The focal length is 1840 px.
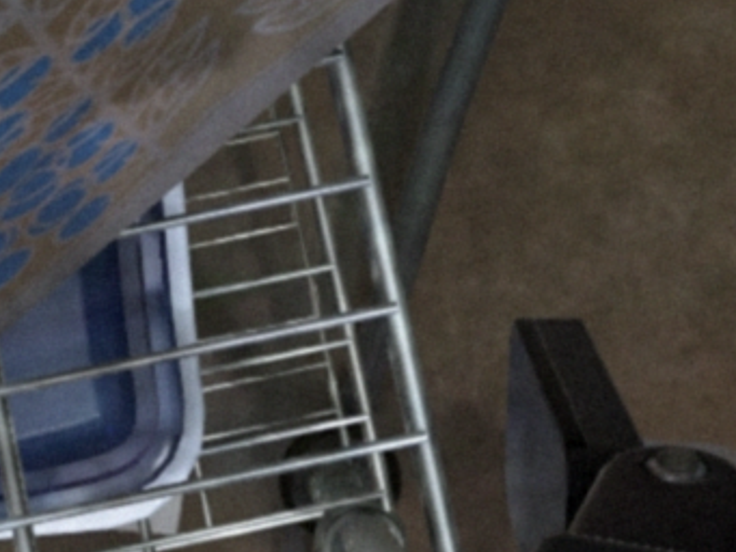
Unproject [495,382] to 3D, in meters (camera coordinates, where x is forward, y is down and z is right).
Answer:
(1.405, 0.081, 0.096)

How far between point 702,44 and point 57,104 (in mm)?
1158

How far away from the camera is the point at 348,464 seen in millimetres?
1163

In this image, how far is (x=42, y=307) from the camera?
0.596 m

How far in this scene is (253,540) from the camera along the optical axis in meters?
1.393

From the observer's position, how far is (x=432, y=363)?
4.610ft

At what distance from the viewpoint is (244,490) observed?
1395mm

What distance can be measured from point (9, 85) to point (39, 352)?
1.009 ft

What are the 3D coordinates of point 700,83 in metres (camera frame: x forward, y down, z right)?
(1.424, -0.149, 0.255)

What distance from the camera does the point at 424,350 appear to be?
140.5 cm

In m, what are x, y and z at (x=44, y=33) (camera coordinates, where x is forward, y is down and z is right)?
(0.290, -0.039, -0.052)

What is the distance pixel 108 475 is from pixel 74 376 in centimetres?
19.0

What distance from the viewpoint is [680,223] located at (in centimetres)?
141.7

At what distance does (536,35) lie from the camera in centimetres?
142.3

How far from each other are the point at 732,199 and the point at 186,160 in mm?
1058

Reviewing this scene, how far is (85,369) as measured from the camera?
0.419 metres
